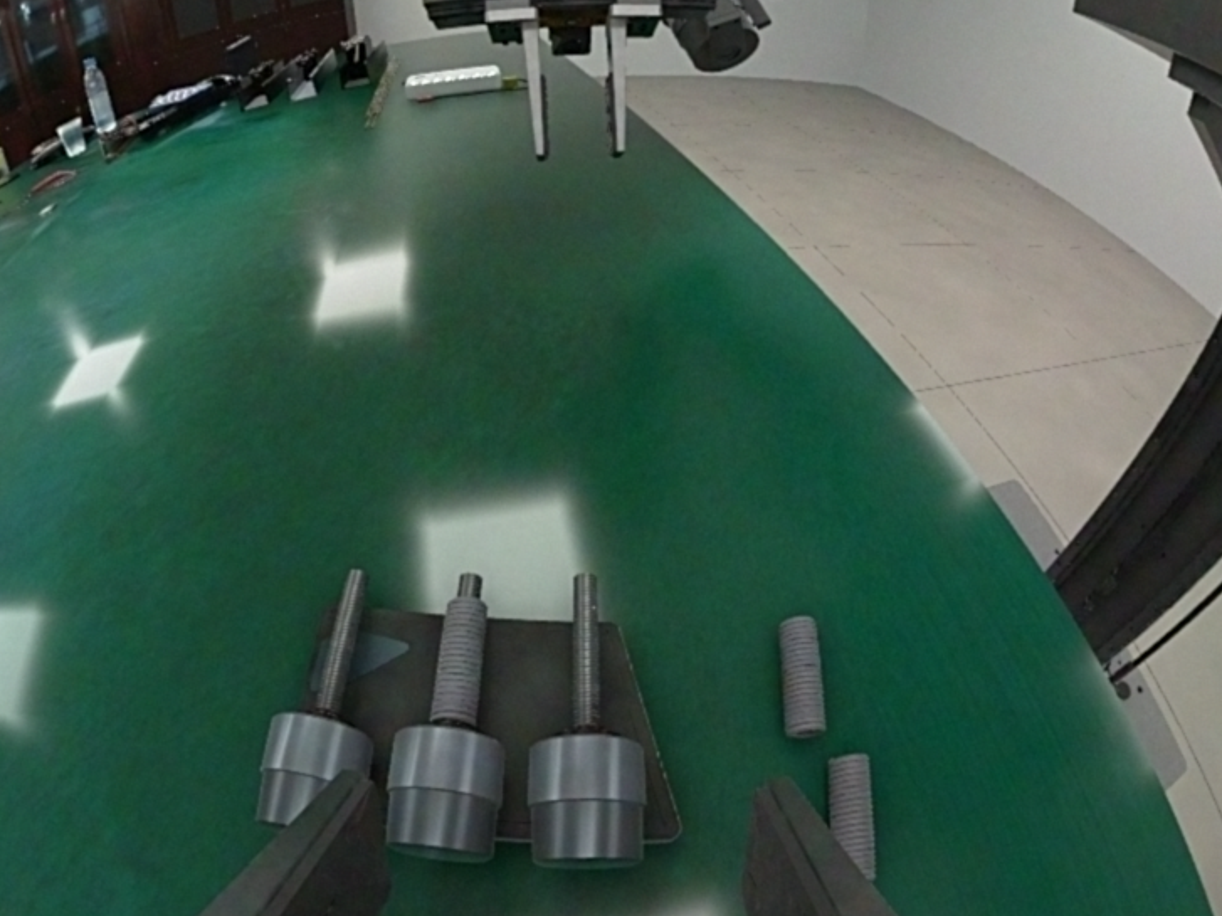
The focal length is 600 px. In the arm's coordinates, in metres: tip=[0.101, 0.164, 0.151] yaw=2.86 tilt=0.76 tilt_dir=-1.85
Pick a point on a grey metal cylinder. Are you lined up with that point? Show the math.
Grey metal cylinder: pixel (315, 733)
Spot straight below the gripper: (579, 882)
Offset right in the picture ≈ -0.073 m
Offset up in the picture ≈ 0.032 m
Picture right, in the arm's axes = (cos(yaw), sin(yaw)) = (cos(2.86), sin(2.86)) = (-0.961, 0.278)
Picture up, in the arm's axes = (-sin(yaw), cos(yaw)) = (-0.278, -0.961)
Move = offset right · picture right + offset up · picture up = -0.073 · (-0.961, 0.278) + 0.032 · (-0.278, -0.961) = (0.061, -0.051) m
New position = tip + move = (0.101, 0.164) + (0.061, -0.051) = (0.162, 0.113) m
Distance to move = √(0.061² + (-0.051)²) = 0.080 m
Lined up (within 0.02 m)? 0.080 ≥ 0.02, so no
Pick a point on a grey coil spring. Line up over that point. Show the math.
Grey coil spring: pixel (458, 644)
Spot straight below the gripper: (579, 882)
Offset right in the picture ≈ -0.036 m
Offset up in the picture ≈ 0.069 m
Picture right, in the arm's axes = (cos(yaw), sin(yaw)) = (cos(2.86), sin(2.86)) = (-0.961, 0.278)
Picture up, in the arm's axes = (-sin(yaw), cos(yaw)) = (-0.278, -0.961)
Move = offset right · picture right + offset up · picture up = -0.036 · (-0.961, 0.278) + 0.069 · (-0.278, -0.961) = (0.015, -0.076) m
New position = tip + move = (0.101, 0.164) + (0.015, -0.076) = (0.116, 0.088) m
Distance to move = √(0.015² + (-0.076)²) = 0.077 m
Already lined up (within 0.02 m)? 0.077 ≥ 0.02, so no
